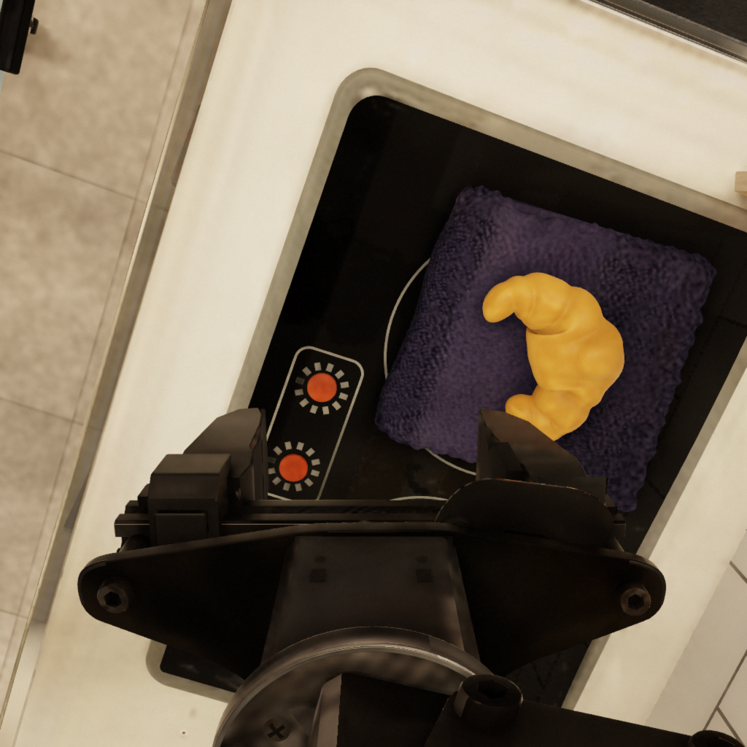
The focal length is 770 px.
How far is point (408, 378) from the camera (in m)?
0.293
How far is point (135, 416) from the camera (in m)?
0.316
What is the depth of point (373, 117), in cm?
28.5
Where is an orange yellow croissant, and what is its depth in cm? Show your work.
Location: (567, 375)
Edges: (540, 272), (576, 428)
Size in the image = √((576 − 540)² + (428 − 272)²) = 160 px
Actual size ≈ 5.9 cm
Distance = focal length × actual size / size in the image = 770 × 5.9 / 160 = 28.4 cm
